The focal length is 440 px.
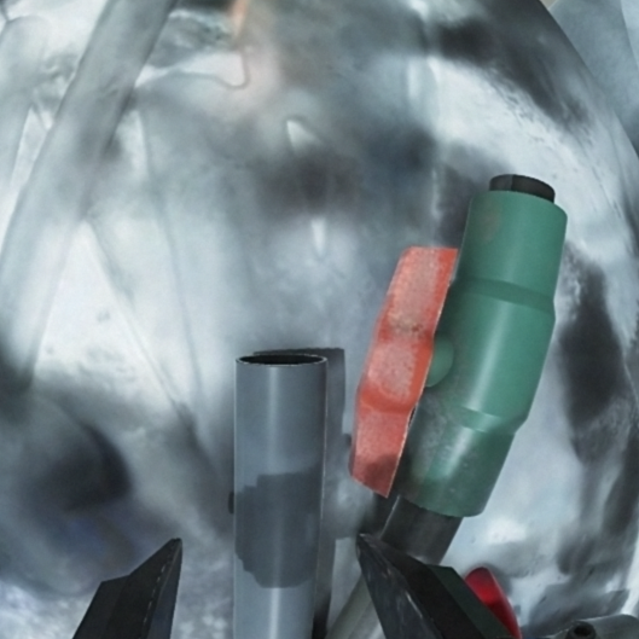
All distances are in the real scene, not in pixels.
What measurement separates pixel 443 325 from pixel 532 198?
1.73 inches

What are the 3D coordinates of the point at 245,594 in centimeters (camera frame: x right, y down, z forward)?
(-1.8, 8.6, 11.7)

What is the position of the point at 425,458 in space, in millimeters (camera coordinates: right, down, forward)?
(31, 40, 120)

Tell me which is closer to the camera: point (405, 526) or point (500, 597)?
point (405, 526)

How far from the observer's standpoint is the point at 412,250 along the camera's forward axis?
11.8 cm

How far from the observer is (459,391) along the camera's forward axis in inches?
4.56

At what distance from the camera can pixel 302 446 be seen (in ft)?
0.376

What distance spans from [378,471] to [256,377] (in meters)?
0.044

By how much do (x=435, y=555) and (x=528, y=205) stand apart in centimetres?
10.5

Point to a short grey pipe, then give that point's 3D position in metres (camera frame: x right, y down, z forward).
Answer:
(283, 555), at (-0.007, 0.068, 0.114)

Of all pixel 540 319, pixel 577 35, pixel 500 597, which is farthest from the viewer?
pixel 577 35

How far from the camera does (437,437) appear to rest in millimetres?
119

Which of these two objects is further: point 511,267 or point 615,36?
point 615,36

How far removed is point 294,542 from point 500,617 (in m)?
0.103

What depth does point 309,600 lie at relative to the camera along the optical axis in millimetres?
121

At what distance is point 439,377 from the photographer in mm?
120

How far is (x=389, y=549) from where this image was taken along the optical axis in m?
0.101

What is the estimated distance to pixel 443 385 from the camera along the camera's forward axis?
0.119 meters
